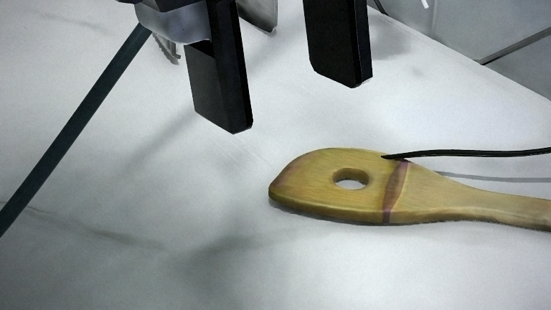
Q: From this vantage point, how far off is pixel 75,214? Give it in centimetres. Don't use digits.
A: Eighty-one centimetres.
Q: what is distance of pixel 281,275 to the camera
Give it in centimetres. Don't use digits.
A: Seventy-seven centimetres.
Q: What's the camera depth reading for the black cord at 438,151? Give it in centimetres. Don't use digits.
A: Eighty-three centimetres.
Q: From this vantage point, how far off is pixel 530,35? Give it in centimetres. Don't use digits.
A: Ninety centimetres.
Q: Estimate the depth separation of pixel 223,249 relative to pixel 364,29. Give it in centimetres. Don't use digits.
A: Forty-one centimetres.
